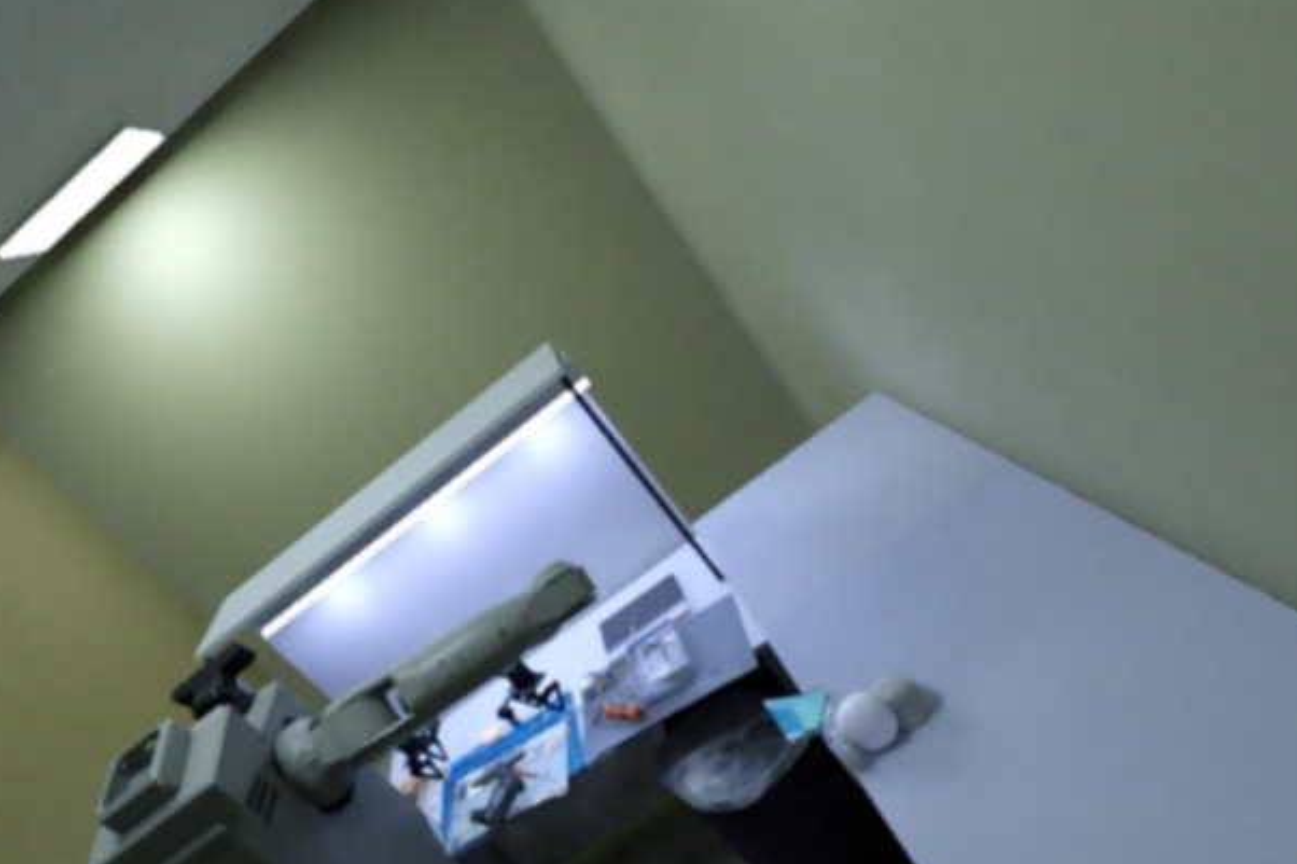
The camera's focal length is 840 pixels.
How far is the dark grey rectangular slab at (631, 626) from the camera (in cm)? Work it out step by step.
True span ≈ 26.3 cm
Opposite edges: (603, 646), (682, 592)
Span in the image = sqrt((682 - 603)^2 + (646 - 592)^2) = 96 px
Distance from the camera = focal length * true span / span in the image = 840 * 26.3 / 96 = 230.1 cm
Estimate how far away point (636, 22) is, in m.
2.038
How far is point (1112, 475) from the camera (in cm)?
140.4
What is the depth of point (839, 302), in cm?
211.4
